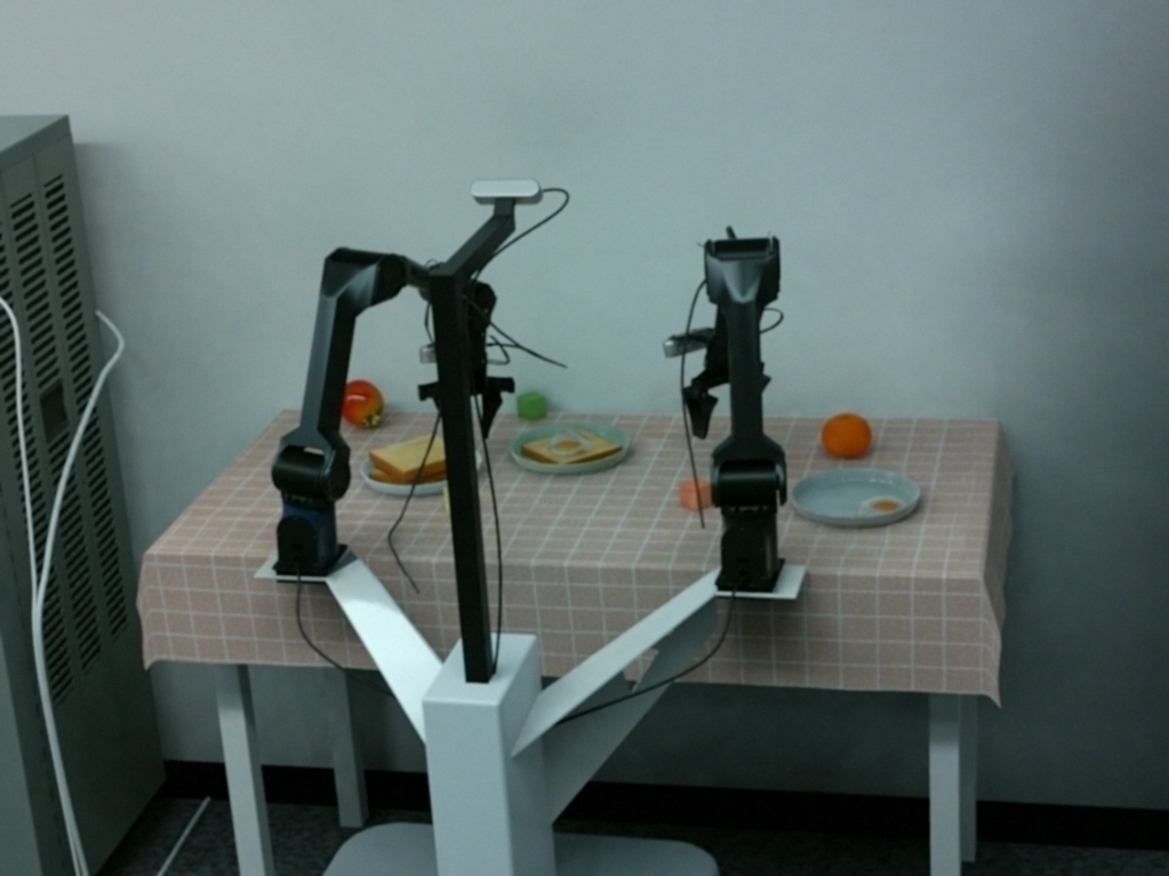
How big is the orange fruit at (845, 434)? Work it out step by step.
True size ≈ 7.5 cm
Edges: (821, 434), (872, 434)
Size in pixels = 872 - 821 = 51 px
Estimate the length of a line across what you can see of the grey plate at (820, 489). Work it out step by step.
True size ≈ 17.8 cm
Edges: (790, 497), (918, 497)
Size in pixels = 918 - 790 = 128 px
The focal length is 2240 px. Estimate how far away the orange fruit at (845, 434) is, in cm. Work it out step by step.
Depth = focal length · true size / size in pixels = 2240 · 7.5 / 51 = 329.4 cm
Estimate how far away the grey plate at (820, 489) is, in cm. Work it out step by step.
Depth = focal length · true size / size in pixels = 2240 · 17.8 / 128 = 311.5 cm
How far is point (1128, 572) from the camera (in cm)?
349.2
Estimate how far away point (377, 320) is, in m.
3.606
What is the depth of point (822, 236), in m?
3.402
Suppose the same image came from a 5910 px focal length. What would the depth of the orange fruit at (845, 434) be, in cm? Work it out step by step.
Depth = focal length · true size / size in pixels = 5910 · 7.5 / 51 = 869.1 cm
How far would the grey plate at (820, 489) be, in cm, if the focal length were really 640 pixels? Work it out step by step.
Depth = focal length · true size / size in pixels = 640 · 17.8 / 128 = 89.0 cm
